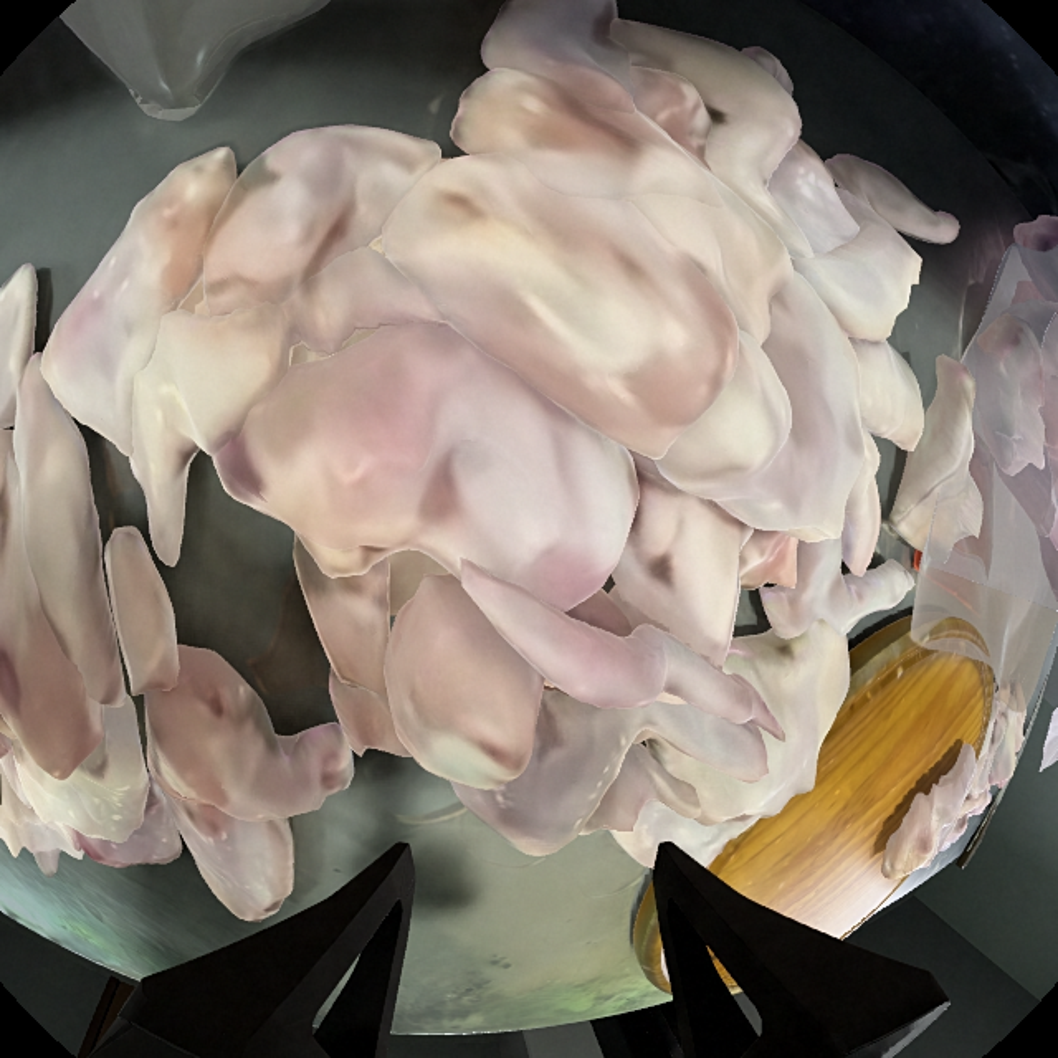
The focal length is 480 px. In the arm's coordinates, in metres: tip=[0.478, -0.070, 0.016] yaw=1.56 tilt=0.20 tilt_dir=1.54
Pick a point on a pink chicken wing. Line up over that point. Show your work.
Pink chicken wing: at (210, 834)
Going straight down, the gripper lands at: (515, 803)
Gap right in the image ≈ -0.106 m
Gap up in the image ≈ -0.025 m
Image right, in the arm's axes = (cos(yaw), sin(yaw)) = (cos(1.56), sin(1.56)) = (0.011, 1.000)
Image up, in the arm's axes = (-sin(yaw), cos(yaw)) = (-1.000, 0.011)
Move = gap right × image right + gap up × image up = -0.106 × (0.011, 1.000) + (-0.025) × (-1.000, 0.011) = (0.024, -0.106) m
Goal = tip + move = (0.478, -0.070) + (0.024, -0.106) = (0.502, -0.176) m
Distance to move = √(0.024² + (-0.106)²) = 0.109 m
Lined up before moving (within 0.02 m)? 0.109 ≥ 0.02, so no
